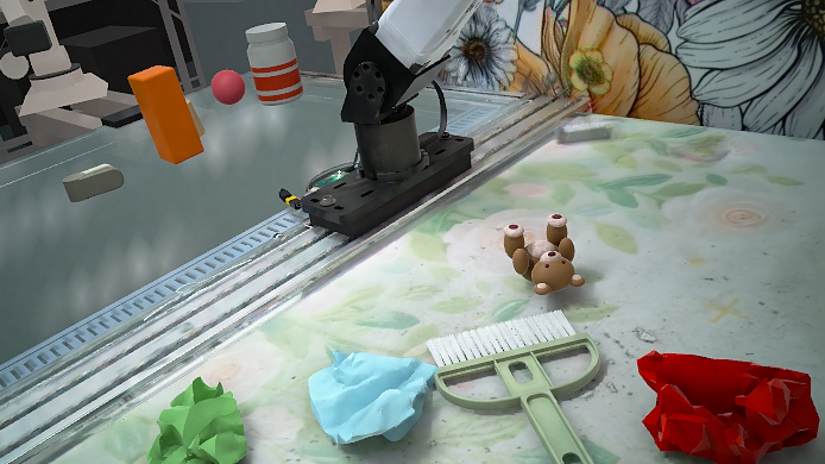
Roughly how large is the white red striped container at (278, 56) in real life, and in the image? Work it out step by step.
True size ≈ 12.0 cm
Edge pixels: (264, 25), (283, 104)
Size in the image = √((283 − 264)² + (104 − 25)²) = 81 px
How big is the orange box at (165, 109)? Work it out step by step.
True size ≈ 12.1 cm
Edge pixels: (149, 69), (185, 160)
Size in the image = √((185 − 149)² + (160 − 69)²) = 98 px
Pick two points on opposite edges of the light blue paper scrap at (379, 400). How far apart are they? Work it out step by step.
True size ≈ 7.3 cm
Edge pixels: (309, 394), (423, 404)
Size in the image = √((423 − 309)² + (404 − 394)²) = 114 px
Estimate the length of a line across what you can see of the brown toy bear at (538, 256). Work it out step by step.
True size ≈ 4.6 cm
Edge pixels: (513, 264), (573, 246)
Size in the image = √((573 − 513)² + (264 − 246)²) = 63 px
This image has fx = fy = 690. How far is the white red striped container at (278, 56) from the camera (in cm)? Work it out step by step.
Depth = focal length × true size ÷ size in the image = 690 × 12.0 ÷ 81 = 102.2 cm
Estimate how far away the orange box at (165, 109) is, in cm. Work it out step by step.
Depth = focal length × true size ÷ size in the image = 690 × 12.1 ÷ 98 = 85.2 cm
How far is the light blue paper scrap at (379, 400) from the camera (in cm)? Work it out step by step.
Depth = focal length × true size ÷ size in the image = 690 × 7.3 ÷ 114 = 44.2 cm
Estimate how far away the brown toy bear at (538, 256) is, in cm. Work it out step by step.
Depth = focal length × true size ÷ size in the image = 690 × 4.6 ÷ 63 = 50.4 cm
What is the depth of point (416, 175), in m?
0.686
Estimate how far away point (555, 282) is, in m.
0.492
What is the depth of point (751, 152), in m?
0.665
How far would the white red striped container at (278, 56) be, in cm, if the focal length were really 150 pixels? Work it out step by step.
Depth = focal length × true size ÷ size in the image = 150 × 12.0 ÷ 81 = 22.2 cm
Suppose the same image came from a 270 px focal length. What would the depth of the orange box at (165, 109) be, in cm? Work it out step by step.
Depth = focal length × true size ÷ size in the image = 270 × 12.1 ÷ 98 = 33.3 cm
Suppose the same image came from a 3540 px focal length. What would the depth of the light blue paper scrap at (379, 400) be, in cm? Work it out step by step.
Depth = focal length × true size ÷ size in the image = 3540 × 7.3 ÷ 114 = 226.7 cm
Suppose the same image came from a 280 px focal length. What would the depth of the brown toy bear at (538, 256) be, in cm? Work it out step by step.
Depth = focal length × true size ÷ size in the image = 280 × 4.6 ÷ 63 = 20.4 cm
